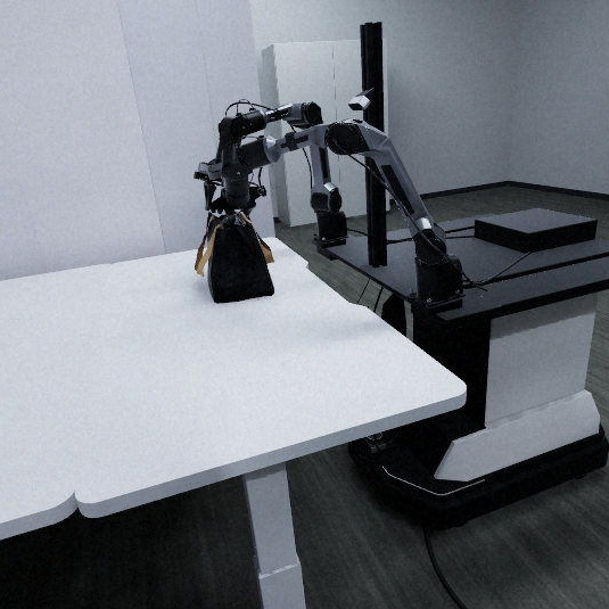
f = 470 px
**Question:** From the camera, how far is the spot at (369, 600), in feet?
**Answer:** I'd say 4.1 feet.

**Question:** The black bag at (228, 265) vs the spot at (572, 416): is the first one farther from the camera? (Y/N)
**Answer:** N

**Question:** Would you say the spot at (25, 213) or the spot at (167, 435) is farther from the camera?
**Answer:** The spot at (25, 213) lies farther out.

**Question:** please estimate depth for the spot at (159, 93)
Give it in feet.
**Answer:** Close to 5.3 feet.

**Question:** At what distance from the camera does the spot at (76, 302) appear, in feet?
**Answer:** Maybe 4.3 feet.

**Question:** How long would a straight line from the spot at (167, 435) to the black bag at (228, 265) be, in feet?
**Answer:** About 1.8 feet.

